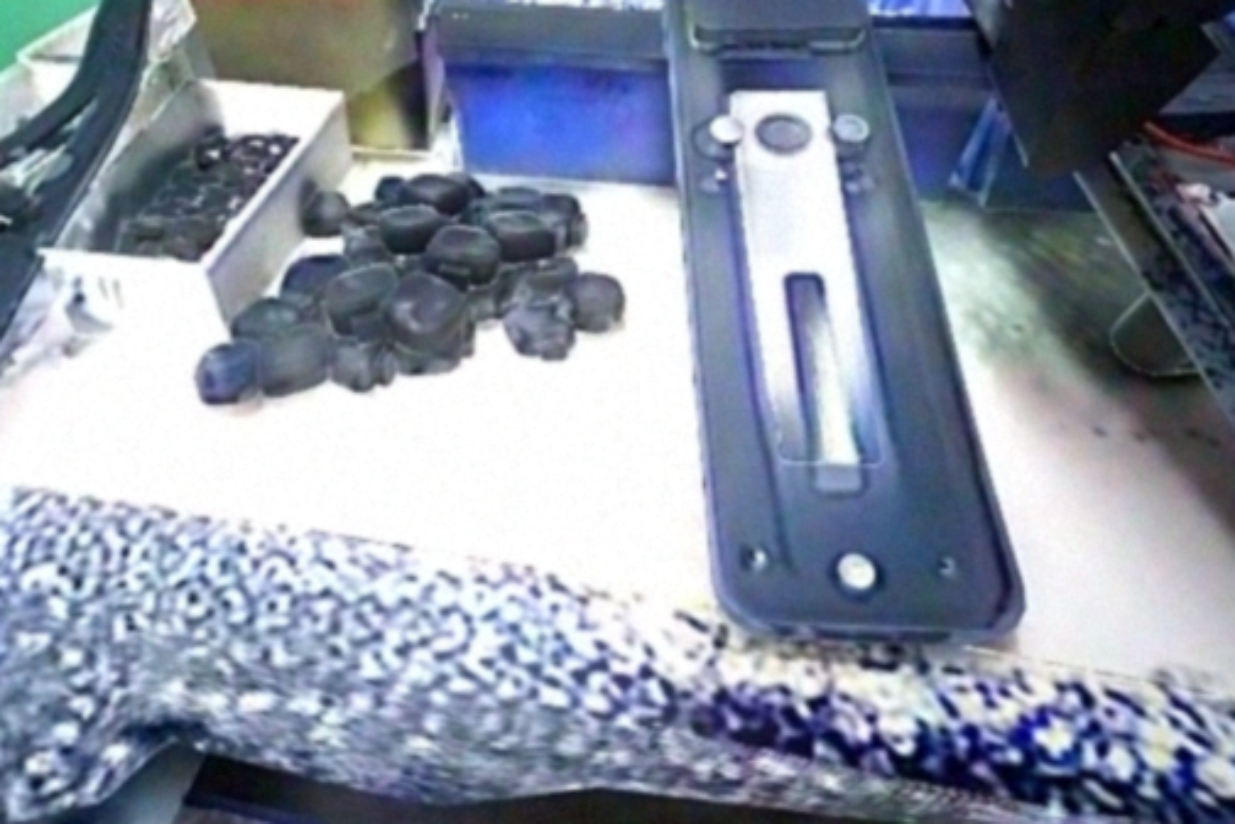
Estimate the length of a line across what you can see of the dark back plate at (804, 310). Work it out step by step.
Actual span ≈ 8.1 cm
Edge pixels: (686, 291), (925, 227)
Span in pixels = sqrt((925 - 686)^2 + (291 - 227)^2) = 247 px
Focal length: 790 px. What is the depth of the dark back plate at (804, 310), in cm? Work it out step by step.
Depth = focal length * actual span / span in pixels = 790 * 8.1 / 247 = 25.9 cm
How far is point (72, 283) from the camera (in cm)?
28.5
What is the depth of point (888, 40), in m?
0.316
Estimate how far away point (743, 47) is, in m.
0.308
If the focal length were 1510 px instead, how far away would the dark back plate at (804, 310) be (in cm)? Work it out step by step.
Depth = focal length * actual span / span in pixels = 1510 * 8.1 / 247 = 49.5 cm
